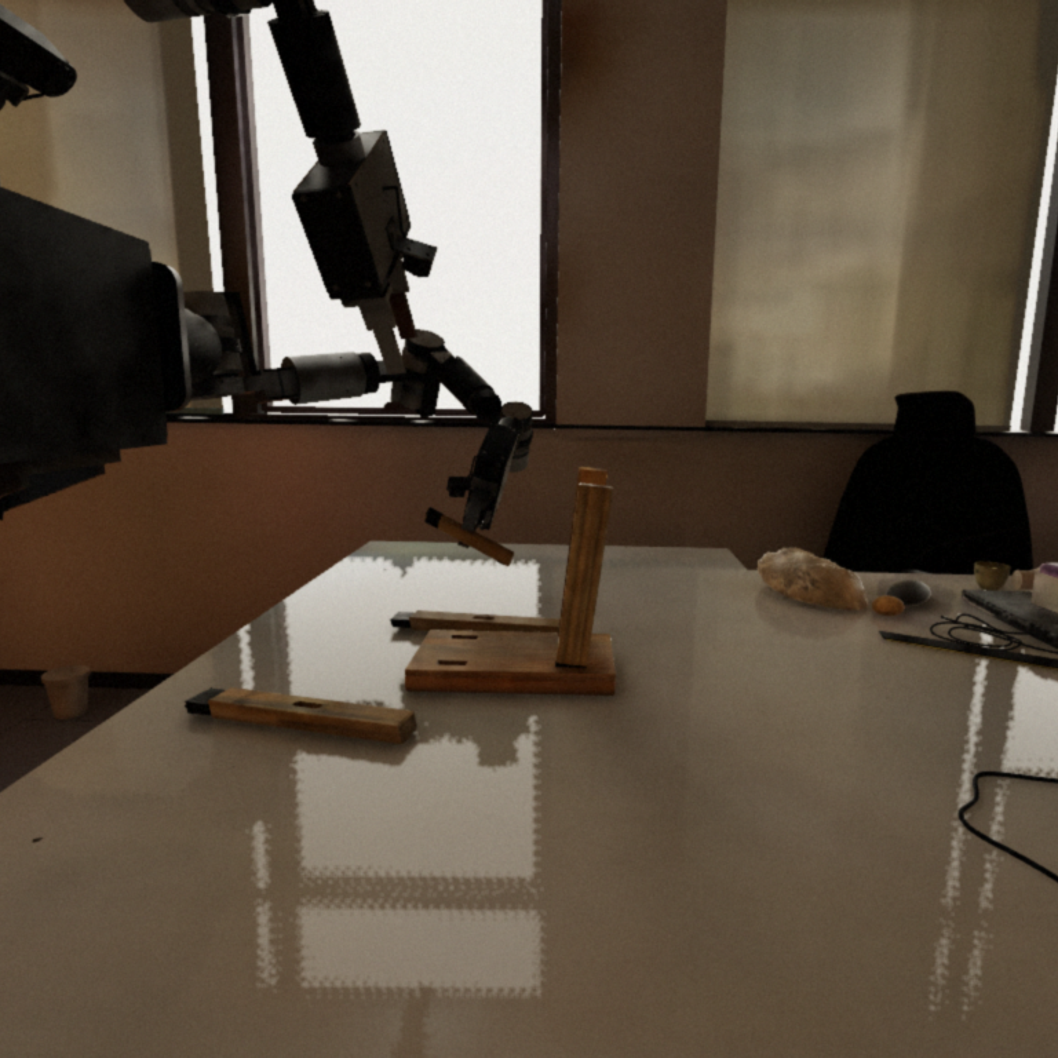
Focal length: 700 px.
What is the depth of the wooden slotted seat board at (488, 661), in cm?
79.3
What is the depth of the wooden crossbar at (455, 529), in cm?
97.6
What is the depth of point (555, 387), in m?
2.38
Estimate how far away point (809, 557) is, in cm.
114.8
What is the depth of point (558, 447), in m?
2.32
